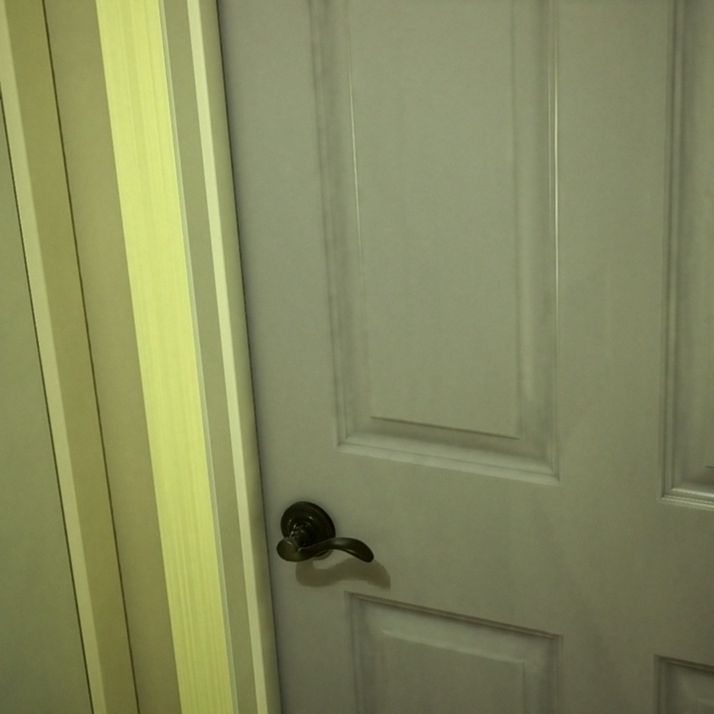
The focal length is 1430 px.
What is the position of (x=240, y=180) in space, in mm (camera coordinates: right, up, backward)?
(-118, 179, -1458)

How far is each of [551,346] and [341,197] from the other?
0.256 meters

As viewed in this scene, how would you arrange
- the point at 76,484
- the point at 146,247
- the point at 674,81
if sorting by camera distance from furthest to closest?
1. the point at 76,484
2. the point at 146,247
3. the point at 674,81

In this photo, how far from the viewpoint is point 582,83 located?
1262 mm

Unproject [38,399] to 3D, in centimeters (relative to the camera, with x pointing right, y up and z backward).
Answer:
(-33.2, -4.4, -148.8)

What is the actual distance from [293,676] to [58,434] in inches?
16.24

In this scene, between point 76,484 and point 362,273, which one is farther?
point 76,484

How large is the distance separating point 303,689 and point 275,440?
1.048ft

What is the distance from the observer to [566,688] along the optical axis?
1.505 m

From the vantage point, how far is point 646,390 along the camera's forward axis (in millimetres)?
1342

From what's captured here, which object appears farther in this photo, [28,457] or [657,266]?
[28,457]

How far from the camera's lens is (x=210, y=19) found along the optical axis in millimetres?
1387

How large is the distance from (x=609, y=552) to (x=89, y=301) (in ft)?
1.956

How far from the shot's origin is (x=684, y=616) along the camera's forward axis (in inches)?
55.54

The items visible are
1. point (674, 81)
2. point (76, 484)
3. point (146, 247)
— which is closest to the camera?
point (674, 81)

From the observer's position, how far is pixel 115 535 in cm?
161.5

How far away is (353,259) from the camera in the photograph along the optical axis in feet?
4.722

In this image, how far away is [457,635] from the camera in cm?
155.3

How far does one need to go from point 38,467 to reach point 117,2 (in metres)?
0.489

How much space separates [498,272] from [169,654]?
617 mm

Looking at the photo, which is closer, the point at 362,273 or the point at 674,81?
the point at 674,81

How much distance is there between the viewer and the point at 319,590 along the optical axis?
1607 millimetres

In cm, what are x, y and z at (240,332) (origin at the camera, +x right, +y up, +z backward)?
(-12.2, 2.6, -150.7)
